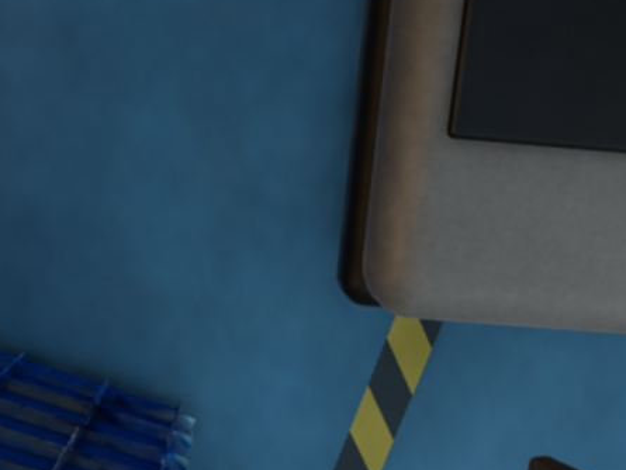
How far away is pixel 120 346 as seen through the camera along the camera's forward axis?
26.46 inches

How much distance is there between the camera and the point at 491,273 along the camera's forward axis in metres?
0.492

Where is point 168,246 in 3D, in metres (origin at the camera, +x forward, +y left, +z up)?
(0.668, 0.149, -0.013)

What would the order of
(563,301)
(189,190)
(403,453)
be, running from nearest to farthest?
1. (563,301)
2. (189,190)
3. (403,453)

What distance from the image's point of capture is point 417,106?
0.481m

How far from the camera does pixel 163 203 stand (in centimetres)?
66.3

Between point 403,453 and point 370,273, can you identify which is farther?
point 403,453

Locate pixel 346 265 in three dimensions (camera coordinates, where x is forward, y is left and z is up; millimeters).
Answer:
(581, -29, -27)

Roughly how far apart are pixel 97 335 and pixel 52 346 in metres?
0.049

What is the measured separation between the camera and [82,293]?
0.662 m

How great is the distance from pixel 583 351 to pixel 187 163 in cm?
46.5

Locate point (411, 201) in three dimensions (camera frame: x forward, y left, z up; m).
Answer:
(0.485, -0.070, 0.023)

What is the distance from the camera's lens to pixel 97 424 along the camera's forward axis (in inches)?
22.51

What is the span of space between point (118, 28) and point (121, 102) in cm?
6.8

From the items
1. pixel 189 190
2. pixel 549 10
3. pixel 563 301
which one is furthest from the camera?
pixel 189 190

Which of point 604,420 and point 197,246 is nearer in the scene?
point 197,246

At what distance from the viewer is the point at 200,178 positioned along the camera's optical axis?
26.16 inches

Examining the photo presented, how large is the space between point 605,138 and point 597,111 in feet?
0.064

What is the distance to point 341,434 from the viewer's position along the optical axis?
70.9 centimetres

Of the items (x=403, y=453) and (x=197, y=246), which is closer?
(x=197, y=246)

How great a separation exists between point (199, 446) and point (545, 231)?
421 mm

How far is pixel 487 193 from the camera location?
0.486 metres

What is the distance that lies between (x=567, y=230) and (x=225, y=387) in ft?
1.232
